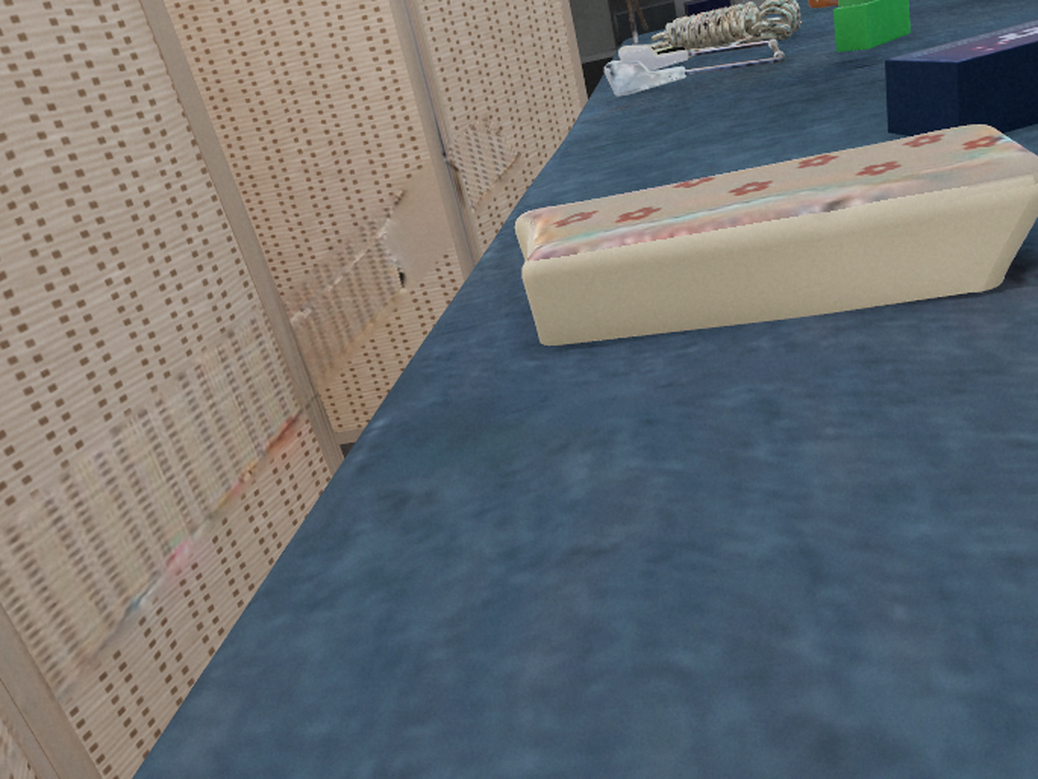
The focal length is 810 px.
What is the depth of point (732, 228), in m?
0.235
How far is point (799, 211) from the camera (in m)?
0.232
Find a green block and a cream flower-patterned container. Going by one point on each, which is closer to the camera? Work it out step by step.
Green block: pixel (875, 23), depth ≈ 67.0 cm
Cream flower-patterned container: pixel (746, 220), depth ≈ 23.5 cm
Depths: 23.5 < 67.0
Answer: cream flower-patterned container
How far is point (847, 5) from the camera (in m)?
0.673
